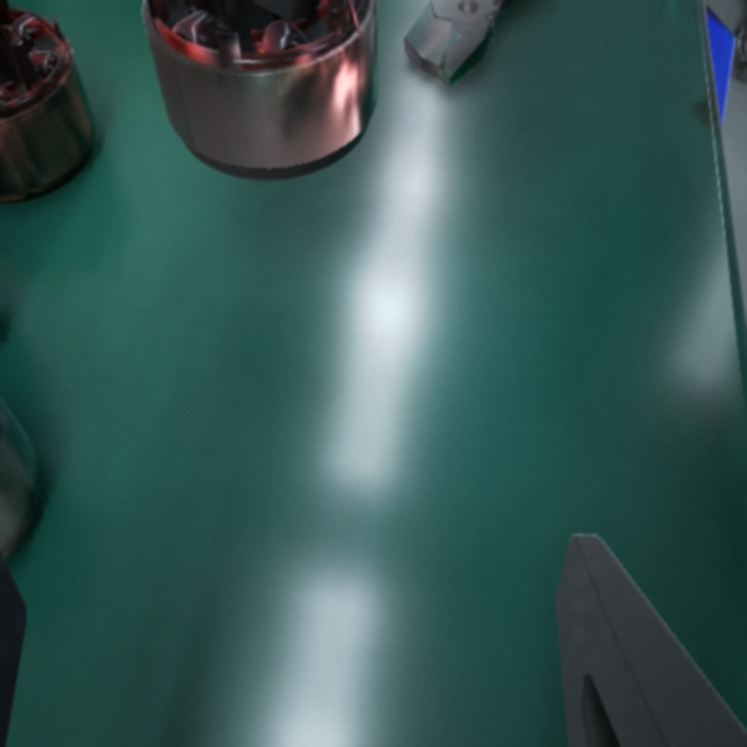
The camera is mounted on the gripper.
Prompt: The pliers @ (x=455, y=50) — how far ahead of the fingertips along the approach axis (mm)? Return JSON.
Response: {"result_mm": 216}

Prompt: Give me the side offset to the pliers @ (x=455, y=50), measured from the fingertips. Measure in mm. Return JSON. Positive means right.
Response: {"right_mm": 37}

Prompt: What is the distance that the fingertips are from the surface at (x=13, y=183) (mm)? Return JSON.
Response: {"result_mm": 186}

